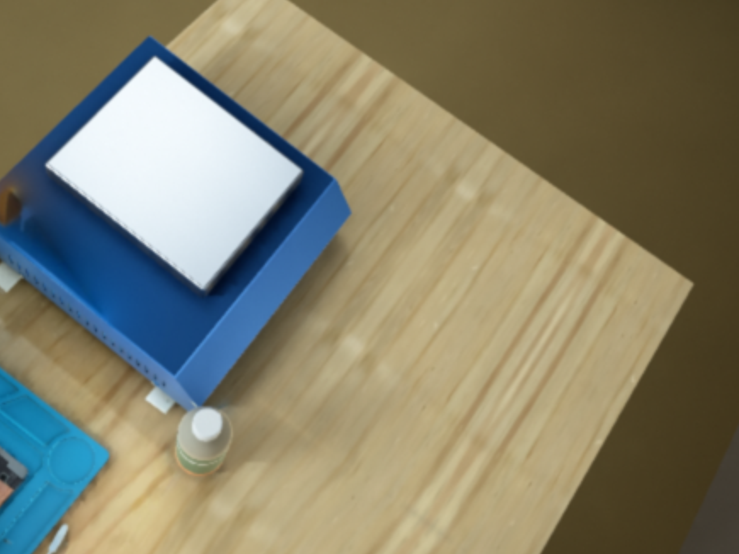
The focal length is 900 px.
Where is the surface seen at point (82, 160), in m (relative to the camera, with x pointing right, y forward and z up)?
(-0.258, 0.796, 0.105)

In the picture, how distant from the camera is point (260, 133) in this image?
0.871m

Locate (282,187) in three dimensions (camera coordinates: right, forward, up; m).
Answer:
(-0.081, 0.830, 0.083)

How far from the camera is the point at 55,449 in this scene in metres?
0.809

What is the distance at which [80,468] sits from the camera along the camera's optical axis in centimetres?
80.8

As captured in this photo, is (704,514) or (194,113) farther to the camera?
(704,514)

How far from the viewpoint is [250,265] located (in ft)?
2.690

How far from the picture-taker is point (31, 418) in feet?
2.672

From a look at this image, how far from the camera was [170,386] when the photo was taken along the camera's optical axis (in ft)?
2.642

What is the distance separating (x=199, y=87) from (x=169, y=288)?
8.35 inches

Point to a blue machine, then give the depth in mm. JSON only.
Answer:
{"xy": [167, 288], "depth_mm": 795}

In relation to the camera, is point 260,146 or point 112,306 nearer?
point 112,306

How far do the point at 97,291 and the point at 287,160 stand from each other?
212mm

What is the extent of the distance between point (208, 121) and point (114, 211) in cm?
12.6

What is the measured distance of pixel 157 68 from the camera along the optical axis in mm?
846

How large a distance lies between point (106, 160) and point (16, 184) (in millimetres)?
84

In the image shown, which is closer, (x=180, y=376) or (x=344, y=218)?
(x=180, y=376)

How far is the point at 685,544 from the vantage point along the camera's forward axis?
1.732 meters
